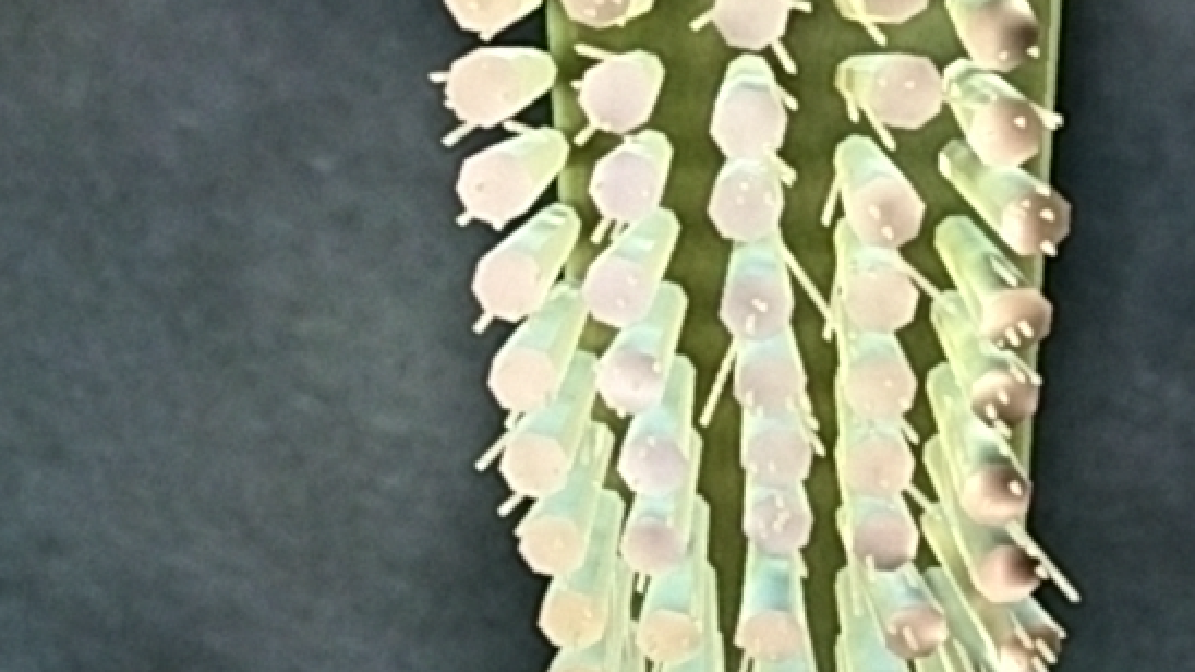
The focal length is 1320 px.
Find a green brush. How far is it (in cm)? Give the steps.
Position in the image: (858, 252)
Endpoints: (488, 383), (1035, 402)
Apparent size = √((1035 - 488)² + (402 - 383)²) = 547 px
Actual size ≈ 3.1 cm
Depth = focal length · actual size / apparent size = 1320 · 3.1 / 547 = 7.5 cm
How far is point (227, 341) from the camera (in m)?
0.097
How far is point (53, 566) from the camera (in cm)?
10.2
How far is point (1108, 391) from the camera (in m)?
0.097
